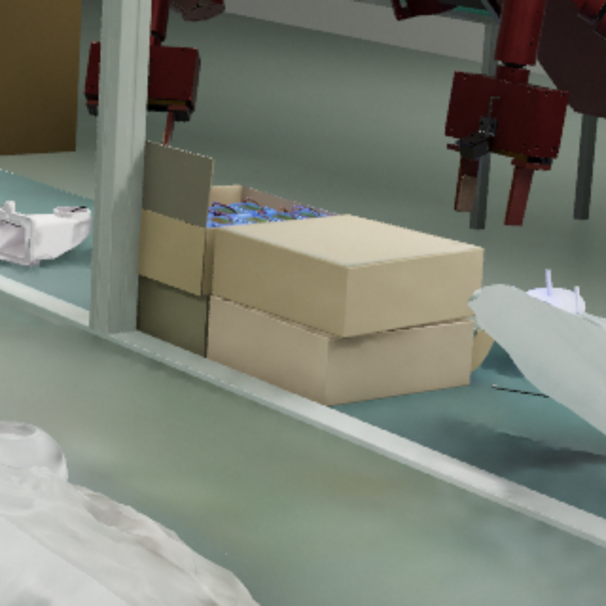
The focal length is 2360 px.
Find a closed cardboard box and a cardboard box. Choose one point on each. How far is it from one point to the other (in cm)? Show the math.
Closed cardboard box: at (364, 266), depth: about 241.5 cm
Cardboard box: at (262, 351), depth: about 251.8 cm
Gap across the image: about 13.4 cm
Depth gap = 251.8 - 241.5 = 10.3 cm
Straight-line distance = sqrt(gap across the image^2 + depth gap^2) = sqrt(13.4^2 + 10.3^2) = 16.9 cm
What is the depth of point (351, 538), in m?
2.035
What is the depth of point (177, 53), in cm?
307.6
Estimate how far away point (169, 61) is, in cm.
307.4
